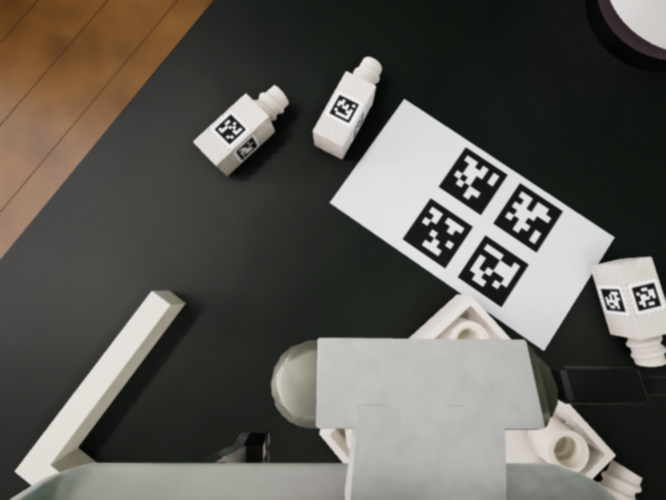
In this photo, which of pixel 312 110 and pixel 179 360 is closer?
pixel 179 360

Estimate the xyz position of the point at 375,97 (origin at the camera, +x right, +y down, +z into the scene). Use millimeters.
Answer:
(41, -146, 324)

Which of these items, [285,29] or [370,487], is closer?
[370,487]

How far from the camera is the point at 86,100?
1.098 metres

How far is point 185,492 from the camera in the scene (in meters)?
0.113

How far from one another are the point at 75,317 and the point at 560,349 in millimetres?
433

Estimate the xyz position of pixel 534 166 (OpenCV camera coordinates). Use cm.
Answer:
(18.9, -7.9, 31.7)

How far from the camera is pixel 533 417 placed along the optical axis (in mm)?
92

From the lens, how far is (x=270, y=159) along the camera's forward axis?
0.318 m

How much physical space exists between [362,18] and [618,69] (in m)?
0.253

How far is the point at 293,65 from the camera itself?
328 mm

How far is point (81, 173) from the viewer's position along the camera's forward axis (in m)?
0.316

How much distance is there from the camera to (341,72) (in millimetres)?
327

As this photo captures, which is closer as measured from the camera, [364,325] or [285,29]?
[364,325]

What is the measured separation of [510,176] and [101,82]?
1.305 metres

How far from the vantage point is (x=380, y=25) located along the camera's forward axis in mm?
332

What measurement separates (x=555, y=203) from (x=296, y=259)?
0.245 m
